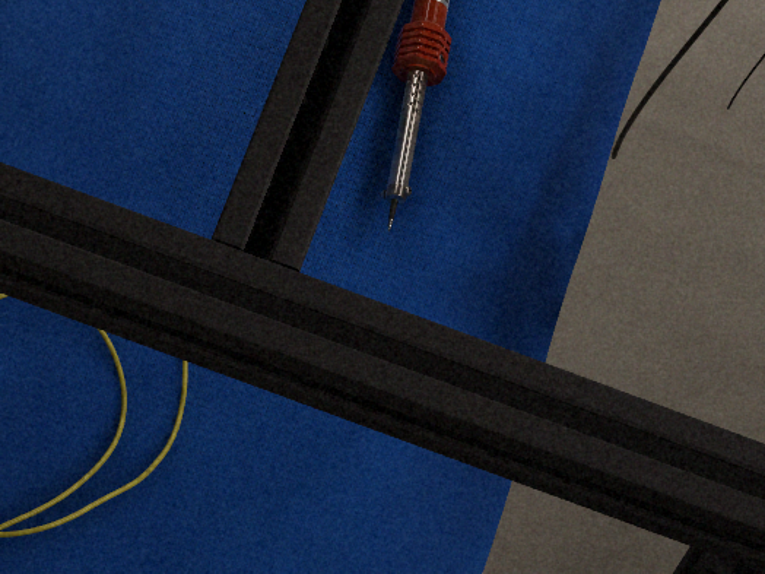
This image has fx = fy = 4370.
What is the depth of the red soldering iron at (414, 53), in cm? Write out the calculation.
Actual span ≈ 2.6 cm
Opposite edges: (395, 50), (448, 60)
Span in pixels = √((448 - 395)² + (60 - 50)²) = 54 px
Distance = focal length × actual span / span in pixels = 4370 × 2.6 / 54 = 210.4 cm
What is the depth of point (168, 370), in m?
2.030
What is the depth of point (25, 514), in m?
1.962
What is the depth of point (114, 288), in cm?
91.3
